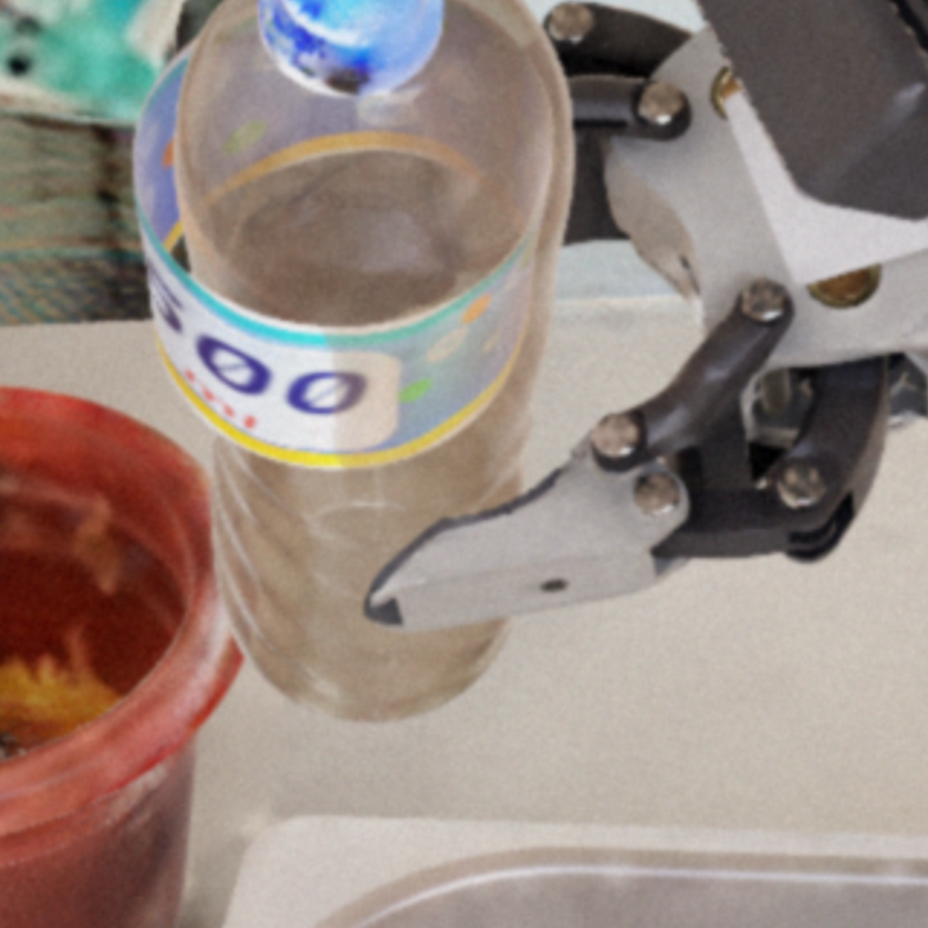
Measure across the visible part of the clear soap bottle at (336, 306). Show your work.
Physical size ≈ 6.6 cm
Edges: (150, 282), (549, 335)
Size in the image = sqrt((549 - 150)^2 + (335 - 282)^2) = 403 px
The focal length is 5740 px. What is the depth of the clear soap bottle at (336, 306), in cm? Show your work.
Depth = focal length * physical size / size in the image = 5740 * 6.6 / 403 = 94.0 cm
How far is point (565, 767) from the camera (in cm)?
119.3
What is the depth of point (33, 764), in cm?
106.7
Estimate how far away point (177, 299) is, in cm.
91.0
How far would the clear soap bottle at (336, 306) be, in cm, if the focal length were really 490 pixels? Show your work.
Depth = focal length * physical size / size in the image = 490 * 6.6 / 403 = 8.0 cm
